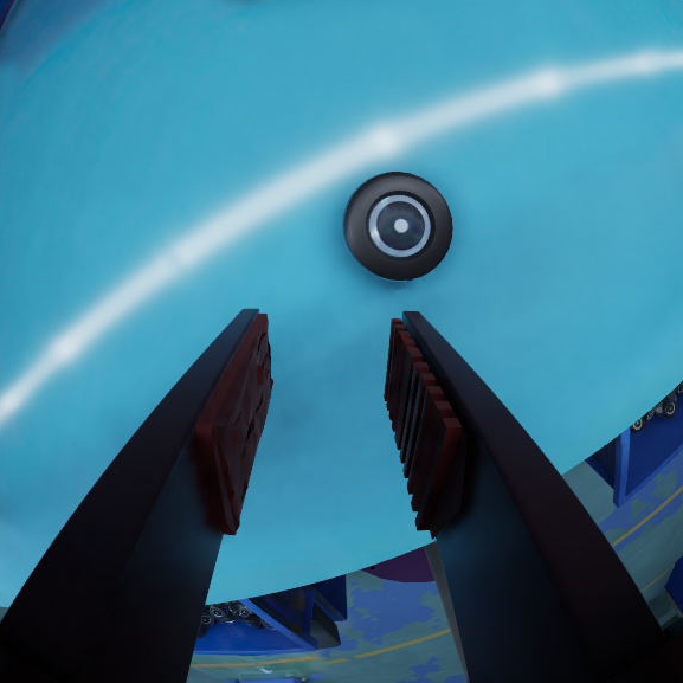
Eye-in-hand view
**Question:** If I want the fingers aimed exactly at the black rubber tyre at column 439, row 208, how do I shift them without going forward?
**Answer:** Right: 1.4 inches; up: 1.4 inches.

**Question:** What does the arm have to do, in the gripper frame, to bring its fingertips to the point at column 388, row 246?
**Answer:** Right: 0.7 inches; up: 0.8 inches; forward: 1.4 inches.

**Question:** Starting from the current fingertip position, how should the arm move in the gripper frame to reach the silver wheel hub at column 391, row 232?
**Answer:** Right: 0.7 inches; up: 1.0 inches; forward: 1.4 inches.

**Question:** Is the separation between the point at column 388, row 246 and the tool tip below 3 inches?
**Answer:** Yes.

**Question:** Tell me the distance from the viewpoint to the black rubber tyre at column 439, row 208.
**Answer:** About 3.9 inches.

